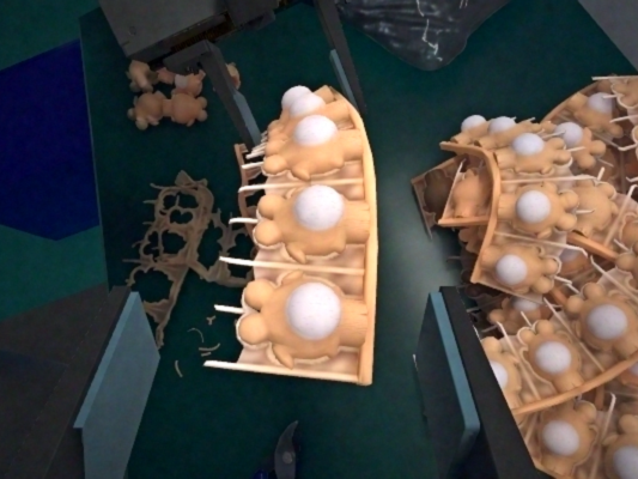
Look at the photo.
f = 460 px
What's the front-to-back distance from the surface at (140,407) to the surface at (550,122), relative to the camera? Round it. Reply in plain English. Depth difference is 22 cm.
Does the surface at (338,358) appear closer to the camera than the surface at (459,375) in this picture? no
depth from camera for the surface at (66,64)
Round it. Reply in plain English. It's roughly 109 cm from the lens.
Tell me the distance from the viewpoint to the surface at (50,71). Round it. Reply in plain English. I'd estimate 109 cm.
